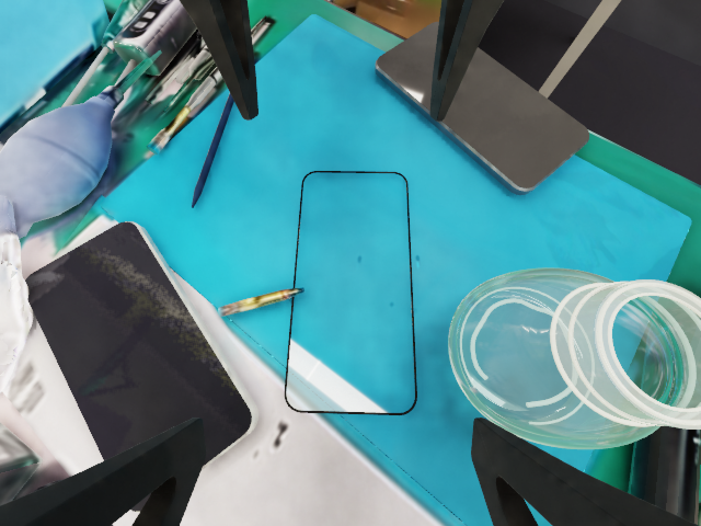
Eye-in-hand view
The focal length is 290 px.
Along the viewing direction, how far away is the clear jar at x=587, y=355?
0.084m

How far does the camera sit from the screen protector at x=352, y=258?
0.176m

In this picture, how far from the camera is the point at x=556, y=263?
0.176m

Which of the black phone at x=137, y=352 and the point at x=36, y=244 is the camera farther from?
the point at x=36, y=244

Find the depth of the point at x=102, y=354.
0.155m

